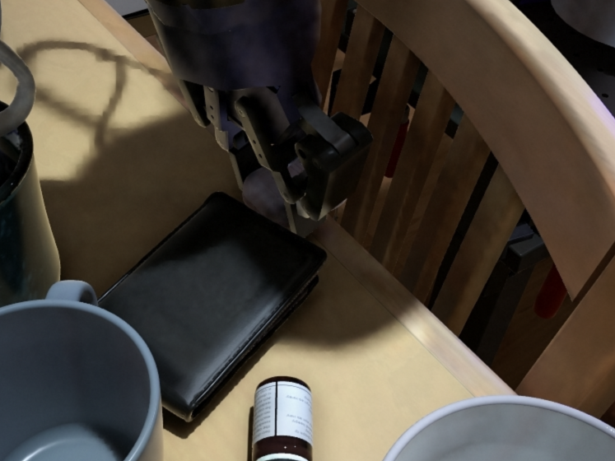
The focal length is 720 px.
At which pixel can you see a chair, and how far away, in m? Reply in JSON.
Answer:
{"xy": [592, 202], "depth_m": 0.324}

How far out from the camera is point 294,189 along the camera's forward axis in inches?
14.57

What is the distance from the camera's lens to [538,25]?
2.113 ft

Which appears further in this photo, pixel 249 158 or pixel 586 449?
pixel 249 158

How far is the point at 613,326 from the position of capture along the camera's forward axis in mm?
314

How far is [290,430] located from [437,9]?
271 millimetres

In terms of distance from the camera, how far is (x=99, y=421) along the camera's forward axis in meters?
0.315

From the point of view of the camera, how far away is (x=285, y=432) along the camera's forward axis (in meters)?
0.303

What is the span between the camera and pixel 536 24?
0.645 m

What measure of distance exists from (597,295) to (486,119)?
128 mm

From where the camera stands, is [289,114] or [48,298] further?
[289,114]

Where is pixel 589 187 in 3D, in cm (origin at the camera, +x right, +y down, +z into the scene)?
(12.5, -1.9, 32.6)

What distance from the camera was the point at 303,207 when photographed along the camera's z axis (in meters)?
0.364

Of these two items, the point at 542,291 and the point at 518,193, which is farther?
the point at 542,291

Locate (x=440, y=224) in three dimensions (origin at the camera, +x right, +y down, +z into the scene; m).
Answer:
(0.085, -0.004, 0.472)

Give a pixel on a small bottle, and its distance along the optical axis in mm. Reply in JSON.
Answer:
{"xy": [275, 397], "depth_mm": 315}

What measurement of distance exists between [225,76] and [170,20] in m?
0.032

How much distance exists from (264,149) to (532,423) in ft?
0.609

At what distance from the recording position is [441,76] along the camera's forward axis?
44.5cm

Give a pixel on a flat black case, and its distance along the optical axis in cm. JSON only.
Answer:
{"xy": [234, 295], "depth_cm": 34.7}
